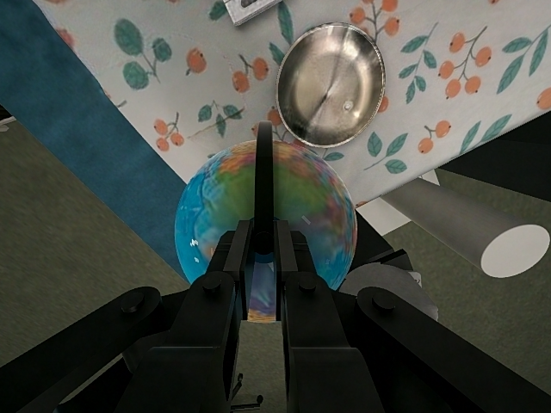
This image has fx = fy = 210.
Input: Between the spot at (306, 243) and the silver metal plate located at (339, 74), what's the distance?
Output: about 28.2 centimeters
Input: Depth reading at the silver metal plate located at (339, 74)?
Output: about 28.1 centimeters
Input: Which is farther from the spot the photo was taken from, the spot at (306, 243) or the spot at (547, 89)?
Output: the spot at (547, 89)
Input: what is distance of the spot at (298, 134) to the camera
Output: about 30.0 centimeters
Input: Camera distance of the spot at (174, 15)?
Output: about 25.0 centimeters
